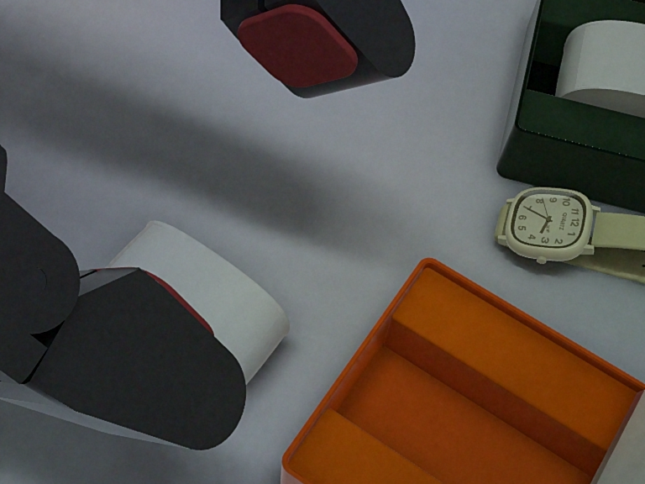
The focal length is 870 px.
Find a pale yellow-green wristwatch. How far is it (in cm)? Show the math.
Pixel: (566, 213)
Opposite edges: (568, 263), (582, 194)
Size in pixels = sqrt((582 - 568)**2 + (263 - 194)**2) = 70 px
Physical size ~ 3.1 cm
Depth = focal length * physical size / size in pixels = 870 * 3.1 / 70 = 38.5 cm
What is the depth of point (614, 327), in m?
0.37
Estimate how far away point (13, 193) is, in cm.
38.9
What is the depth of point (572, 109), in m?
0.39
